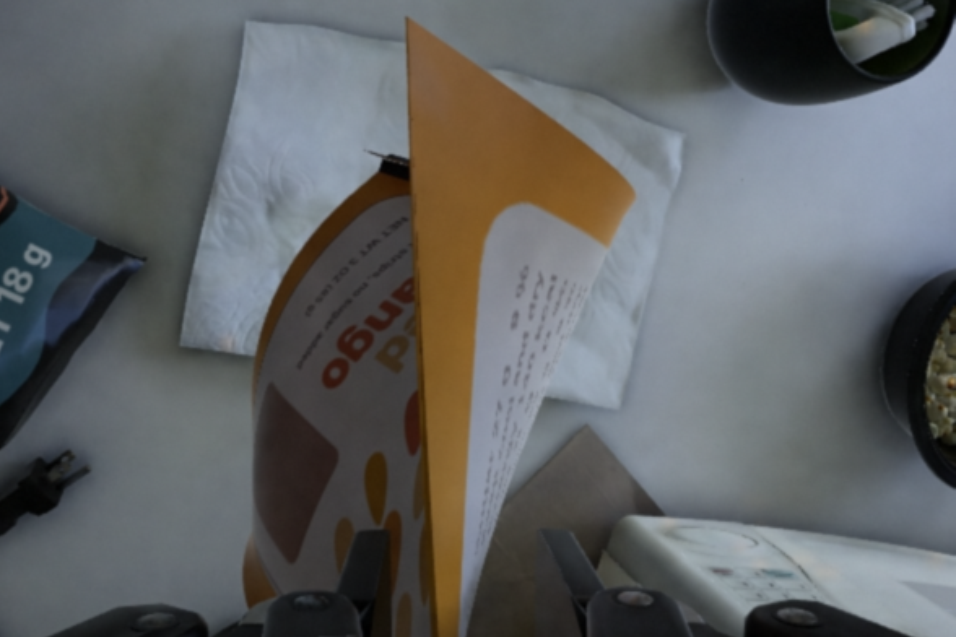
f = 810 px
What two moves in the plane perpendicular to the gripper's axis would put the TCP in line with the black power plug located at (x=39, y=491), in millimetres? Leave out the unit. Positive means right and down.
(-206, 43)

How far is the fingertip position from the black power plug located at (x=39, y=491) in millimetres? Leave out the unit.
339

